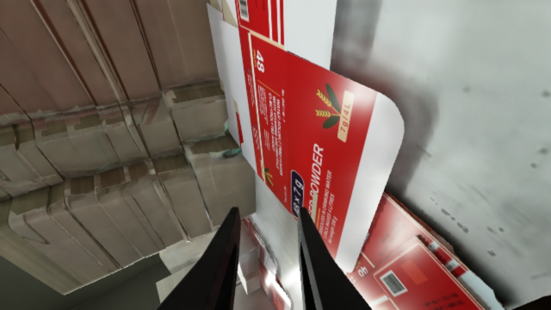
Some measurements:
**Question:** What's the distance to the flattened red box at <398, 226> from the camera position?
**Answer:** 0.186 meters

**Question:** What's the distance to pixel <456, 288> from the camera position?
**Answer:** 0.156 meters

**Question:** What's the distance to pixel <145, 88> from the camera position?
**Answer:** 0.409 meters

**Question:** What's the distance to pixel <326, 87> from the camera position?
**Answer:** 0.183 meters

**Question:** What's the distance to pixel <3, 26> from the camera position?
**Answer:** 0.295 meters

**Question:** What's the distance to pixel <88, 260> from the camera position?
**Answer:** 0.449 meters

